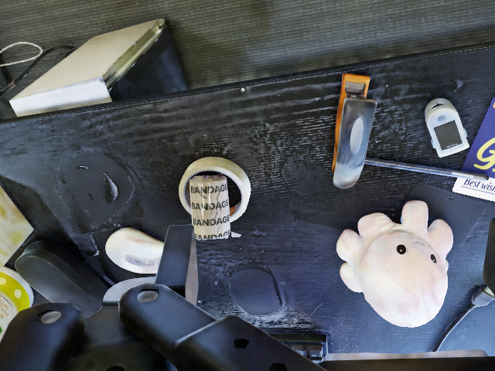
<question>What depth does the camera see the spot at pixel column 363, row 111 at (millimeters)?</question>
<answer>567 millimeters.</answer>
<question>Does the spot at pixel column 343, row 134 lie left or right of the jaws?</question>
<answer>Right.</answer>
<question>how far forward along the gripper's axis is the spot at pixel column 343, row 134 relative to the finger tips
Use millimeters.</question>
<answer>413 millimeters.</answer>
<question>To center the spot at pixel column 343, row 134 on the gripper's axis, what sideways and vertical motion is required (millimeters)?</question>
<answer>Right by 87 millimeters; down by 78 millimeters.</answer>
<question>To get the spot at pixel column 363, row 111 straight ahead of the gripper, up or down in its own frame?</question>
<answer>Down.</answer>
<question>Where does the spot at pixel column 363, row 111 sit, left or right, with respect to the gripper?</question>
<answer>Right.</answer>
